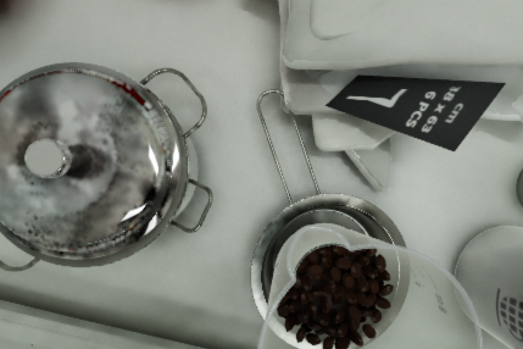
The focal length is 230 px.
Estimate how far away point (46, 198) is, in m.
0.104
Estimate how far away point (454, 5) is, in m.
0.097
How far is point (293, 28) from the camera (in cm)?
10.9
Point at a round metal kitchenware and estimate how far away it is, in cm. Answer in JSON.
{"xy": [105, 166], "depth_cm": 10.5}
